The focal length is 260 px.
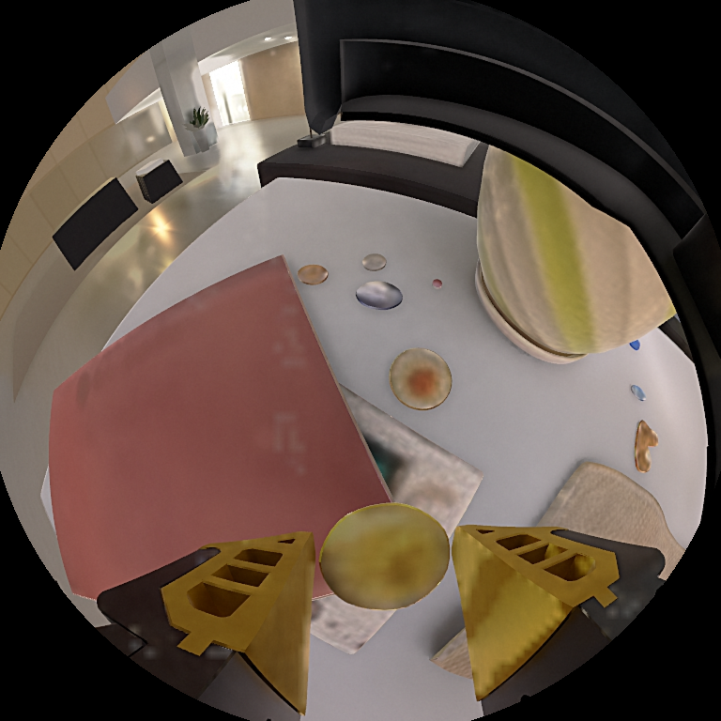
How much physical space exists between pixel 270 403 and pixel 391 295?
0.13 metres

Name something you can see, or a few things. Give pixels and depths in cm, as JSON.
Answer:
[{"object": "yellow disc", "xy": [380, 574], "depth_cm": 6.8}, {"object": "round beige orange disc", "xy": [414, 372], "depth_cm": 17.9}]

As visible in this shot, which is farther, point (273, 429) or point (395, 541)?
point (273, 429)

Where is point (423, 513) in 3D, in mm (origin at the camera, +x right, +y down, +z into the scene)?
(22, 53, 77)

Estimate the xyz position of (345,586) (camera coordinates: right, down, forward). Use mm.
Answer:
(-5, 78, 66)

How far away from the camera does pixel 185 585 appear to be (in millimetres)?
27

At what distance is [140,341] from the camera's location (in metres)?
0.19

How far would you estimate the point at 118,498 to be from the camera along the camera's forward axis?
12.2cm

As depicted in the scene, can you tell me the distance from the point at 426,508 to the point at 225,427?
13.8cm

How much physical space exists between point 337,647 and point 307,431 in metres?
0.15

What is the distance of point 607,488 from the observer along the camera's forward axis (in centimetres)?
11.5

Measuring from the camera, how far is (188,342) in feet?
0.60

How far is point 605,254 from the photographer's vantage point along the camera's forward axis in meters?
0.07

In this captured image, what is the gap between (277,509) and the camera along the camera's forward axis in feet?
0.42

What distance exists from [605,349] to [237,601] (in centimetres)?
22.3

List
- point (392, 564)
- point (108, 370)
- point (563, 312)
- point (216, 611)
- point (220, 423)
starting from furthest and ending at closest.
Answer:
point (108, 370) > point (220, 423) > point (563, 312) > point (392, 564) > point (216, 611)

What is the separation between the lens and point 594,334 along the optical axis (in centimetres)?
11.0

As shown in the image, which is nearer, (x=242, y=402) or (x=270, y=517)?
(x=270, y=517)
